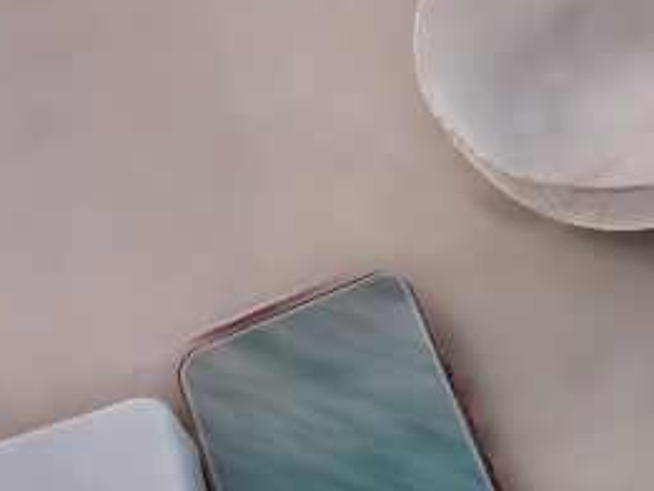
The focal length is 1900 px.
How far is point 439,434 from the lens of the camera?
0.54m

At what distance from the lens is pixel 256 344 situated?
571 mm

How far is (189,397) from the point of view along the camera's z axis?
0.57 metres

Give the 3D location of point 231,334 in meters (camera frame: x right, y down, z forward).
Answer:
(-0.029, 0.027, 0.575)

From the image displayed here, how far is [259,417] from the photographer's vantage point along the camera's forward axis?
0.56 metres

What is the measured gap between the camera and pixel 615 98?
1.948 feet

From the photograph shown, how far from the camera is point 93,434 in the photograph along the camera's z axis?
1.793 feet

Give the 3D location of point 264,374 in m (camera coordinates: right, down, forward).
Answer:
(-0.019, 0.038, 0.565)

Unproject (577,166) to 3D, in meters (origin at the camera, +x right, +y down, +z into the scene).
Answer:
(0.077, -0.024, 0.584)

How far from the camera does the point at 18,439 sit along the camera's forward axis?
1.811ft

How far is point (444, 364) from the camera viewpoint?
55.3 centimetres

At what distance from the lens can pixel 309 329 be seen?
22.40 inches
